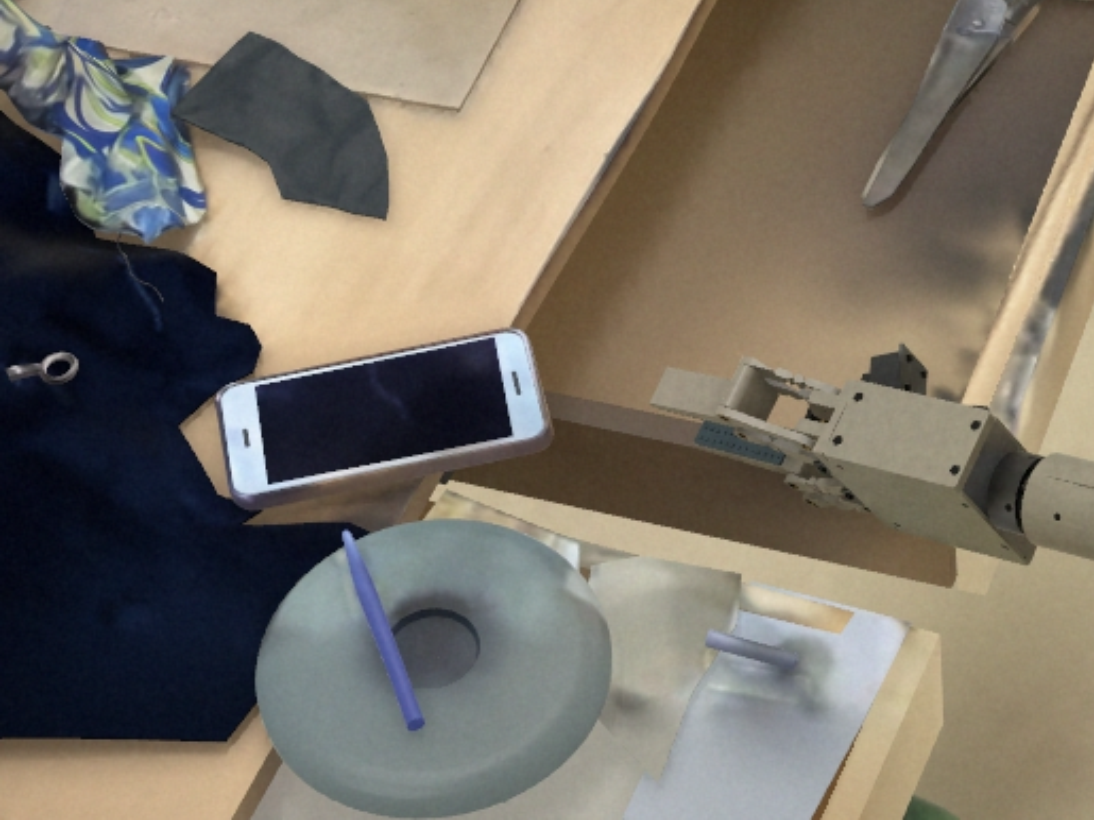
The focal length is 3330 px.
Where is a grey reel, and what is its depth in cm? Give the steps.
Position in the image: (536, 691)
Edge pixels: (263, 726), (603, 612)
Size in pixels = √((603 - 263)² + (726 - 612)²) = 359 px
Physical size ≈ 16.9 cm
Distance from the camera = focal length · physical size / size in pixels = 3330 · 16.9 / 359 = 156.8 cm
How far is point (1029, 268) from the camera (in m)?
1.772
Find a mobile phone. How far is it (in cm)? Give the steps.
Position in the image: (328, 432)
Edge pixels: (223, 450), (541, 386)
Size in pixels = √((541 - 223)² + (450 - 386)²) = 324 px
Physical size ≈ 16.3 cm
Distance from the camera = focal length · physical size / size in pixels = 3330 · 16.3 / 324 = 167.5 cm
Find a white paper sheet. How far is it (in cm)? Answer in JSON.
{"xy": [725, 755], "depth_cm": 157.0}
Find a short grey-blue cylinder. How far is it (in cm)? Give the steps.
Position in the image: (780, 659)
Edge pixels: (706, 637), (796, 661)
Size in pixels = √((796 - 706)² + (661 - 637)²) = 93 px
Physical size ≈ 4.5 cm
Distance from the camera = focal length · physical size / size in pixels = 3330 · 4.5 / 93 = 161.1 cm
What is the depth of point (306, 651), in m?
1.588
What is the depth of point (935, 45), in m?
1.979
